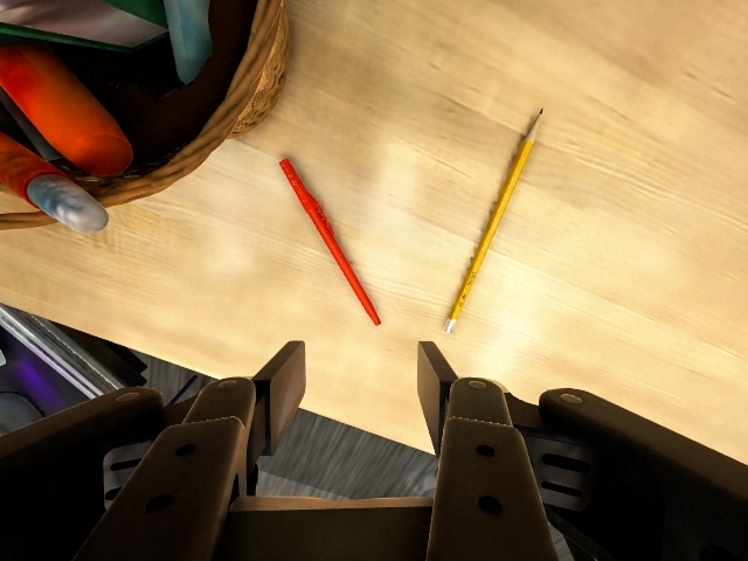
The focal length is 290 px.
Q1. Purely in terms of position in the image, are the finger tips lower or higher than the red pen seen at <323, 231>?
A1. Lower.

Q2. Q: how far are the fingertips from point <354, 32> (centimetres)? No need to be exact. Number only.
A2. 20

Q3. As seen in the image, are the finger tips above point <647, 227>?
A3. No.

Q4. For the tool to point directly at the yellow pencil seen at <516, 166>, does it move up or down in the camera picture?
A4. up

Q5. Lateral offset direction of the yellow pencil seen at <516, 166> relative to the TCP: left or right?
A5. right

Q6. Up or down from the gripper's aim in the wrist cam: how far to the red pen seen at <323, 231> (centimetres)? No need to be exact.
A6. up 6

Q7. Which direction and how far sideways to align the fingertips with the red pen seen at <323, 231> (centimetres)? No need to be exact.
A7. left 3

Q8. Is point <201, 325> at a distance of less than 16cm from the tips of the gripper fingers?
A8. No.

